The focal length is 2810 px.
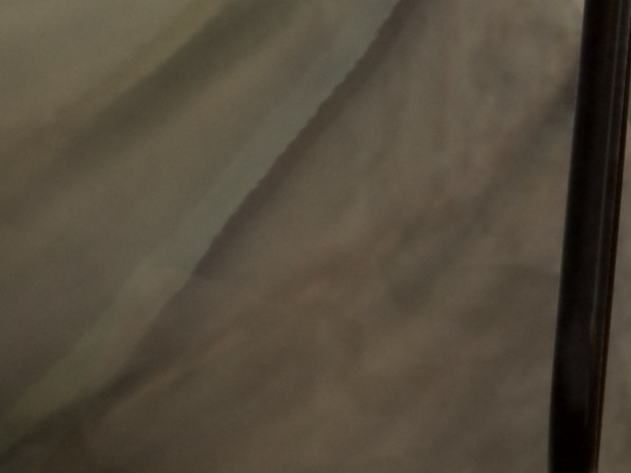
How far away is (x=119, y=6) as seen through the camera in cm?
38.4

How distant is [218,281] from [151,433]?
1.43 inches

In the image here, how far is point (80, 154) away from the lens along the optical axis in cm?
40.0

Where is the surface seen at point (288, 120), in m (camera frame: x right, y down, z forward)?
(-0.004, -0.017, 0.415)

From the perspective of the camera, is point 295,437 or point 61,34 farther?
point 295,437

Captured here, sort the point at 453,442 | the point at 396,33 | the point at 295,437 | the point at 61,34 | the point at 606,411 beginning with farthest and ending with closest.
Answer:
the point at 606,411 → the point at 453,442 → the point at 295,437 → the point at 396,33 → the point at 61,34

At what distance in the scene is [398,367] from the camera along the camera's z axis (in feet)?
1.574

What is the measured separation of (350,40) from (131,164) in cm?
3.7

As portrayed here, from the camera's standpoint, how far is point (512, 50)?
45.2 cm

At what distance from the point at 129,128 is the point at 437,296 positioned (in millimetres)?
89

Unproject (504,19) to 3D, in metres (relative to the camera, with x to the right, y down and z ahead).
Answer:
(0.030, -0.034, 0.444)

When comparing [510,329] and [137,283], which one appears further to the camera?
[510,329]

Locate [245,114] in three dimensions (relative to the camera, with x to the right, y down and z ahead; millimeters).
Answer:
(-10, -18, 409)

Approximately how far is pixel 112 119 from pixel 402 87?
5.0 cm

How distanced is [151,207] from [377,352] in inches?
2.79

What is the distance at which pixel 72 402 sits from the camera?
0.442 m

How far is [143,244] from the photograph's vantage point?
0.420 meters

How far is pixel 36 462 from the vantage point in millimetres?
452

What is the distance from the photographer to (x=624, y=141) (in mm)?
457

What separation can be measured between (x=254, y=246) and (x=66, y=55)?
0.058 metres

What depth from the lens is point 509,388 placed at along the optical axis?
0.510 meters

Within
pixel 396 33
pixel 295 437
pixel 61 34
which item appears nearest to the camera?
pixel 61 34

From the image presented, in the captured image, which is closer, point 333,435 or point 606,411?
point 333,435
